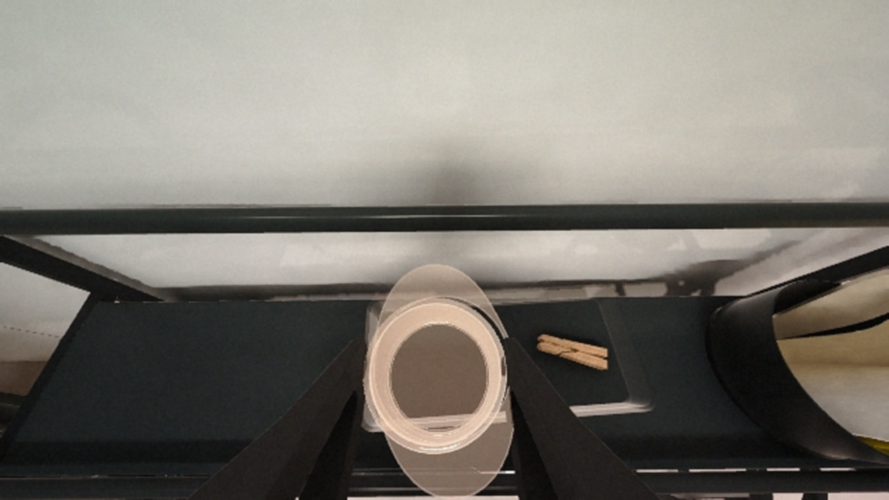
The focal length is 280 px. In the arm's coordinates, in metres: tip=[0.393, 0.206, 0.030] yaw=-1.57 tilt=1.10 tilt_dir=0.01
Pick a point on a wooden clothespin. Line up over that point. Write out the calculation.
Wooden clothespin: at (557, 346)
Where the gripper would land: (440, 372)
Gap right in the picture ≈ 0.066 m
Gap up in the picture ≈ 0.013 m
Picture right, in the arm's axes = (cos(yaw), sin(yaw)) = (cos(-1.57), sin(-1.57)) = (0.001, -1.000)
Picture up, in the arm's axes = (-sin(yaw), cos(yaw)) = (1.000, 0.001)
Move = gap right × picture right + gap up × picture up = 0.066 × (0.001, -1.000) + 0.013 × (1.000, 0.001) = (0.013, -0.066) m
Goal = tip + move = (0.393, 0.206) + (0.013, -0.066) = (0.406, 0.140) m
Distance to move = √(0.013² + (-0.066)²) = 0.067 m
Lined up to begin with (within 0.02 m)? 0.067 ≥ 0.02, so no
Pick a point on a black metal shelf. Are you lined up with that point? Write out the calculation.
Black metal shelf: at (184, 392)
Where the gripper would land: (440, 372)
Gap right in the picture ≈ -0.142 m
Gap up in the picture ≈ -0.010 m
Picture right, in the arm's axes = (cos(yaw), sin(yaw)) = (cos(-1.57), sin(-1.57)) = (0.001, -1.000)
Picture up, in the arm's axes = (-sin(yaw), cos(yaw)) = (1.000, 0.001)
Move = gap right × picture right + gap up × picture up = -0.142 × (0.001, -1.000) + (-0.010) × (1.000, 0.001) = (-0.010, 0.142) m
Goal = tip + move = (0.393, 0.206) + (-0.010, 0.142) = (0.383, 0.348) m
Distance to move = √((-0.010)² + 0.142²) = 0.142 m
Lined up (within 0.02 m)? 0.142 ≥ 0.02, so no
